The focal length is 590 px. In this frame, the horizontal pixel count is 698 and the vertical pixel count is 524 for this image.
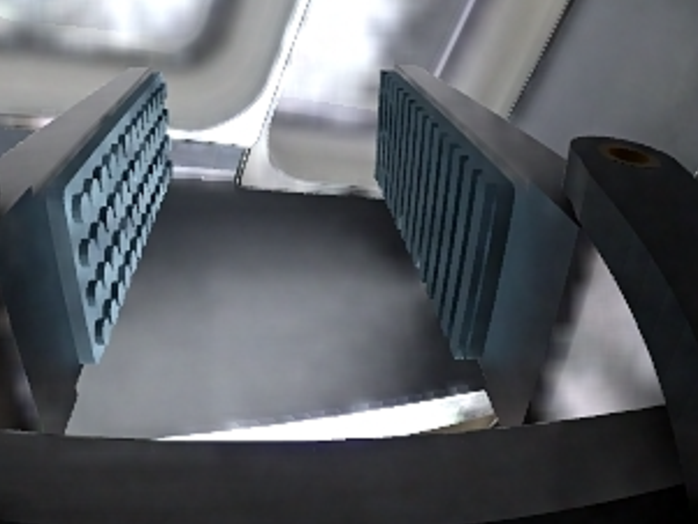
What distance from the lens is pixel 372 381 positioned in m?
0.447

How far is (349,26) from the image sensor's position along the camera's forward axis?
19.89 inches

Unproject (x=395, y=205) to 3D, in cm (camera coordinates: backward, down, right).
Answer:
(-9.9, -1.0, 0.8)

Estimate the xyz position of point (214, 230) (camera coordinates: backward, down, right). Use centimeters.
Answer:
(-50.7, -2.7, -11.8)

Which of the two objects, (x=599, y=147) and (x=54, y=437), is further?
(x=599, y=147)

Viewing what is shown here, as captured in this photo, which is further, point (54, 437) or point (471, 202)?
point (471, 202)

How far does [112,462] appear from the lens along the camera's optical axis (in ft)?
0.074

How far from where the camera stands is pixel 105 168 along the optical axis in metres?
0.062

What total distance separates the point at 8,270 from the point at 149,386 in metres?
0.343

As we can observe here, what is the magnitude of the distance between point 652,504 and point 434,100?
0.071 meters

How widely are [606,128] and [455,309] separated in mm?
462

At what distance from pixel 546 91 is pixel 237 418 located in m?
0.395

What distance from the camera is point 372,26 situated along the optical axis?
515 millimetres

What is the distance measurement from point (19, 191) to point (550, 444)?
0.046 m

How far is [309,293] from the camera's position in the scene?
0.495 metres

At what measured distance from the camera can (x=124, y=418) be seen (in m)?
0.333

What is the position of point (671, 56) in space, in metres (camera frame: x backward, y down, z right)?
(-0.404, -0.158, 0.264)

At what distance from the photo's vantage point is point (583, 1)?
1.541 ft

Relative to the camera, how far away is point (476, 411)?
1.715ft
